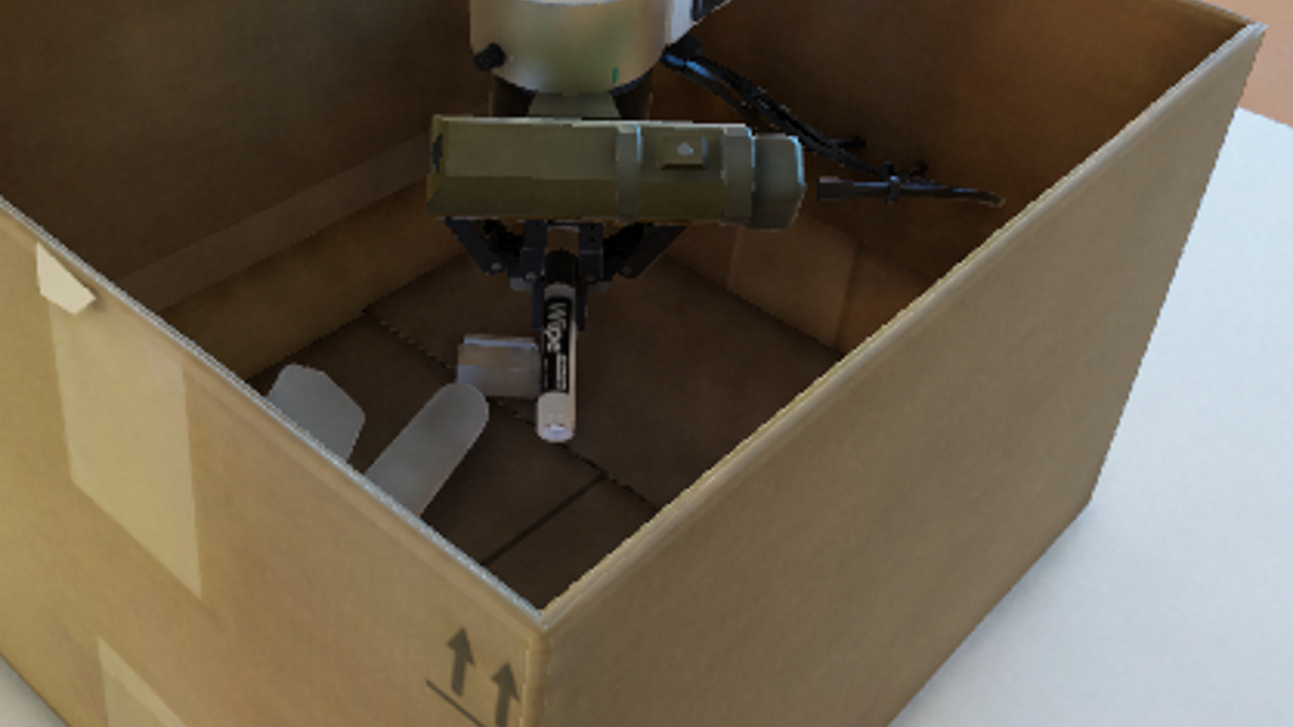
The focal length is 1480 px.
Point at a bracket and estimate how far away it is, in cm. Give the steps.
Location: (518, 375)
Endpoints: (457, 366), (537, 366)
Apparent size = 537 - 457 = 80 px
Physical size: about 4.2 cm
Distance from the camera = focal length * physical size / apparent size = 1480 * 4.2 / 80 = 77.7 cm
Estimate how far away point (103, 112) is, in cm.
63.0
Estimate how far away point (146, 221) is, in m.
0.674
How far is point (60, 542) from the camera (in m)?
0.531
